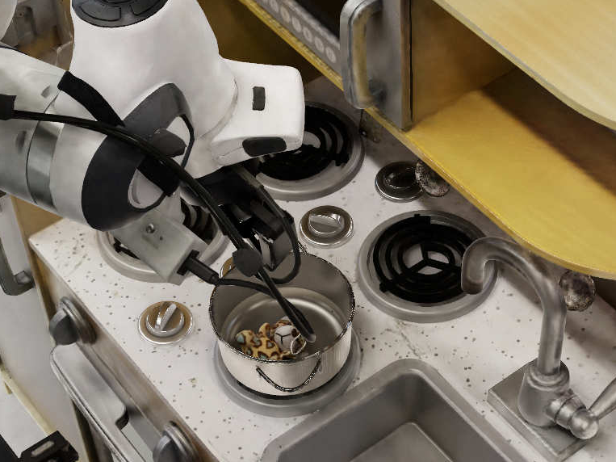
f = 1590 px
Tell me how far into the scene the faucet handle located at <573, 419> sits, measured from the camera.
4.4 ft
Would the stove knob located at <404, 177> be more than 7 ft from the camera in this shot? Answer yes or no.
no
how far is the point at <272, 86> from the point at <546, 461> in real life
1.4 ft
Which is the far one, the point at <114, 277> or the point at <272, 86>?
the point at <114, 277>
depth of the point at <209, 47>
3.6 ft
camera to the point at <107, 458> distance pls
6.1 ft
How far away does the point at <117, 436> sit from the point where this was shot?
5.2 ft
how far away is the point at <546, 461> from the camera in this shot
4.5 ft
